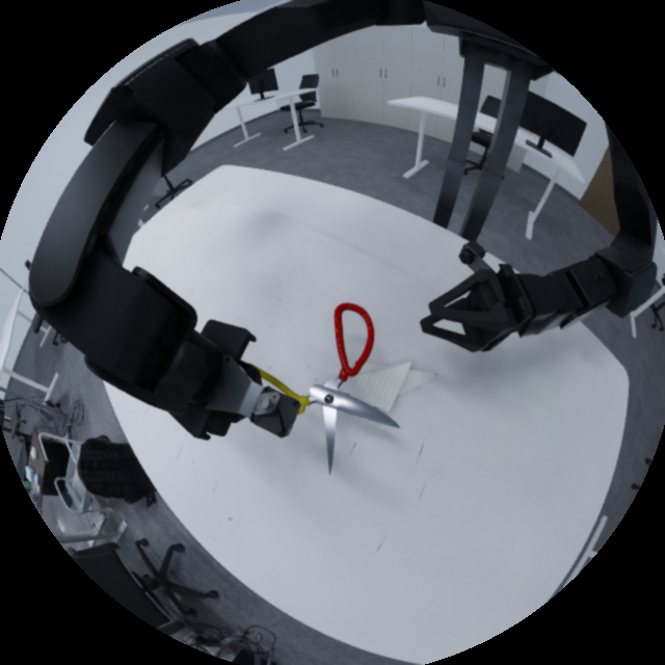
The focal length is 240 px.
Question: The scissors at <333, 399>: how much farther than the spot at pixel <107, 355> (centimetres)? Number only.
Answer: 16.7

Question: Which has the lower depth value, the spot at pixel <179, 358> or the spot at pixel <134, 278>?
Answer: spot at pixel <134, 278>

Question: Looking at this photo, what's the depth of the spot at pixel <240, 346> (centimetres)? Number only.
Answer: 18.5

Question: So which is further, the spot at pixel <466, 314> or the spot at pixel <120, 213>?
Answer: spot at pixel <466, 314>

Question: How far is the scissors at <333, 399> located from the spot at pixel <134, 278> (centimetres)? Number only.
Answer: 22.2

